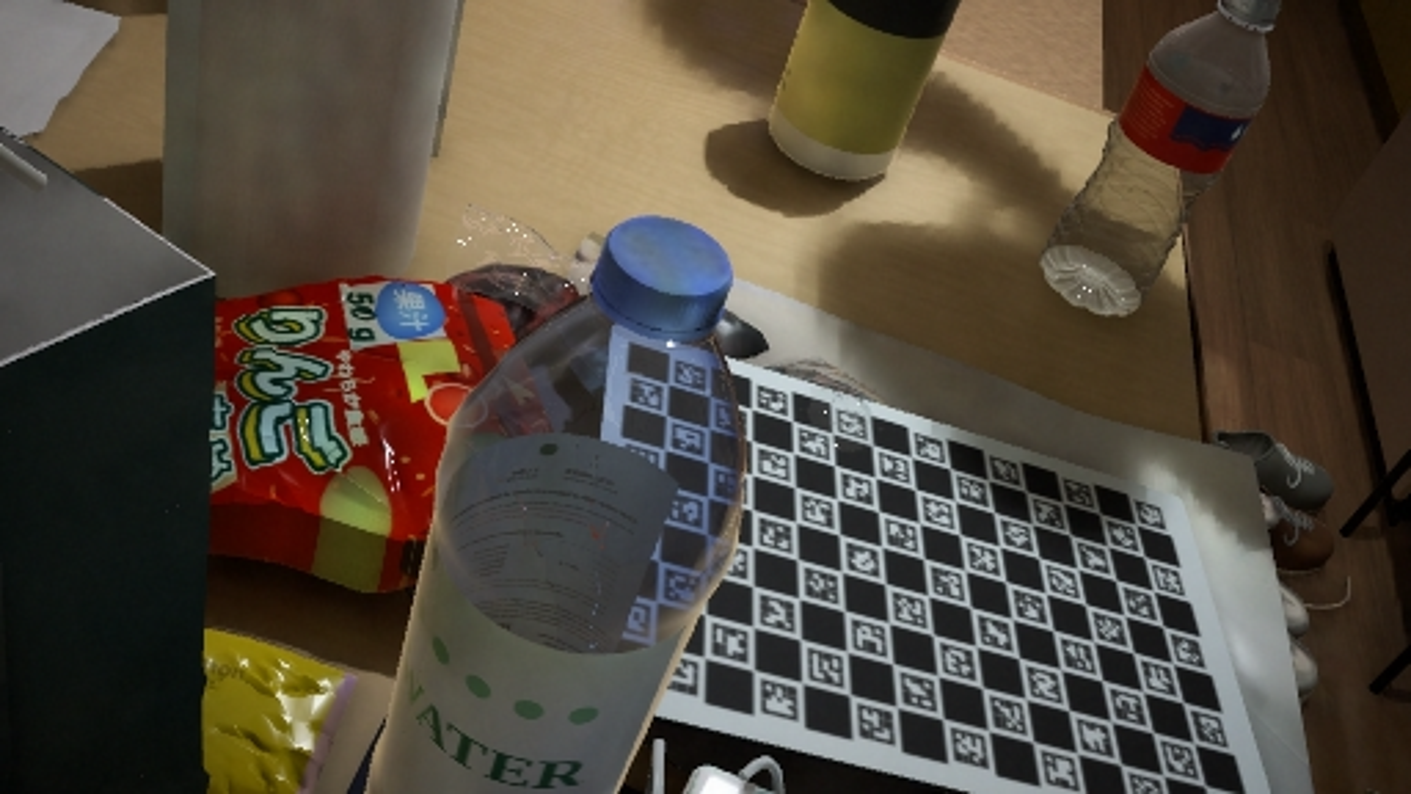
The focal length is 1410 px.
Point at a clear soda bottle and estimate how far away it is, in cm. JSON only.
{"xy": [1219, 62], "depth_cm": 73.6}
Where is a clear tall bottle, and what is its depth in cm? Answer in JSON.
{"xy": [538, 464], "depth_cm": 33.0}
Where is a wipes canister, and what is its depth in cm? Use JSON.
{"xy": [861, 117], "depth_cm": 84.3}
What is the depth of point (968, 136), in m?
0.966
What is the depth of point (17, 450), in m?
0.259
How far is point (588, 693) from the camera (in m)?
0.370
